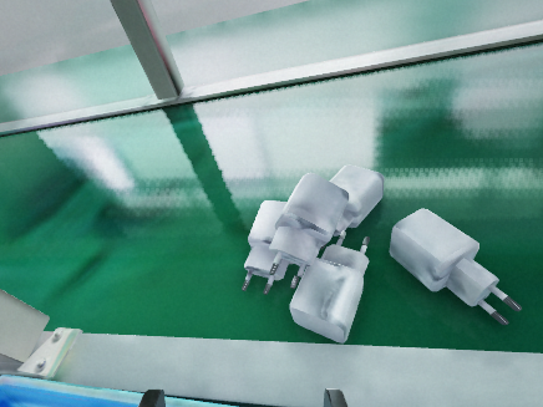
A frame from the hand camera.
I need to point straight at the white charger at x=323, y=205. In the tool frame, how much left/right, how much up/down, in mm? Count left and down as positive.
-51, -53
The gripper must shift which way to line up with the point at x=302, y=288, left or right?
right
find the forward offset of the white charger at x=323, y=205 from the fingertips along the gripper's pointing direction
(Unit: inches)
4.7
